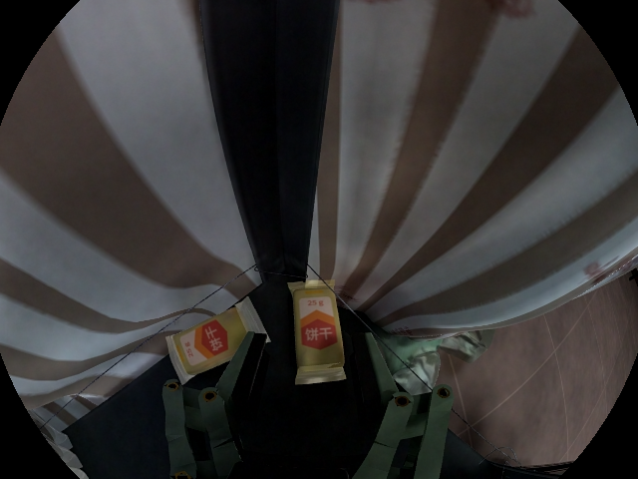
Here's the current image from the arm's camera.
the loose yellow packet at pixel x=326, y=366 z-depth - 16 cm
camera depth of the spot at pixel x=277, y=280 - 22 cm
Euclidean the loose yellow packet at pixel x=326, y=366–the spot at pixel x=277, y=280 - 9 cm
the spot at pixel x=226, y=340 → the spot at pixel x=246, y=88 length - 17 cm
